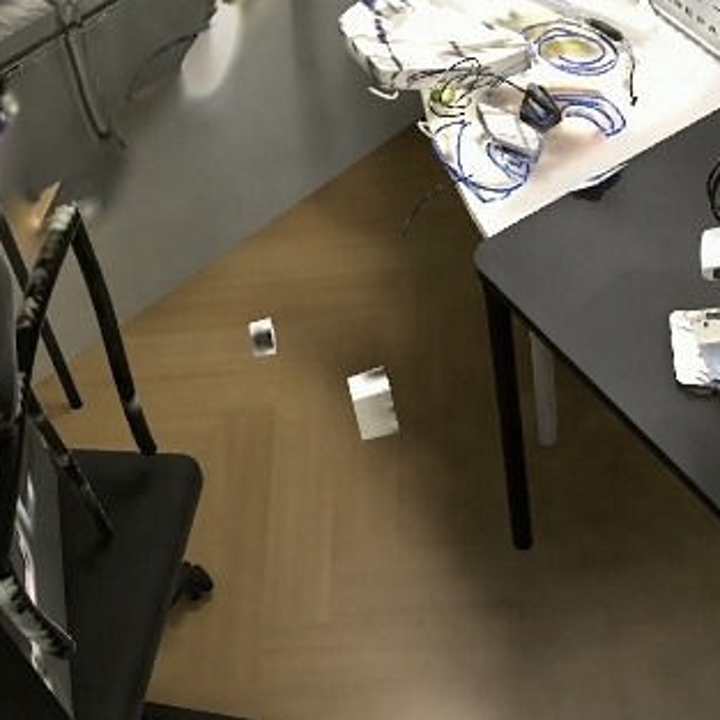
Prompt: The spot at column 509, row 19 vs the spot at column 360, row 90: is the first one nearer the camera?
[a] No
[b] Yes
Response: [b] Yes

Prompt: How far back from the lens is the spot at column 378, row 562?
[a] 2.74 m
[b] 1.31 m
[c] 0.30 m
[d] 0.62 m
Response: [a] 2.74 m

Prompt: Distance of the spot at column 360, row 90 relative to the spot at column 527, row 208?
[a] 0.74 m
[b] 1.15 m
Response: [b] 1.15 m

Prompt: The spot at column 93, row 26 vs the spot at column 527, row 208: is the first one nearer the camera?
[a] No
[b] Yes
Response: [a] No

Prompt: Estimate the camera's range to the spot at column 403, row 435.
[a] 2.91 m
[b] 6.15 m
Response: [a] 2.91 m

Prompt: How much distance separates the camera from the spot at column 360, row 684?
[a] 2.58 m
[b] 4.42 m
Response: [a] 2.58 m

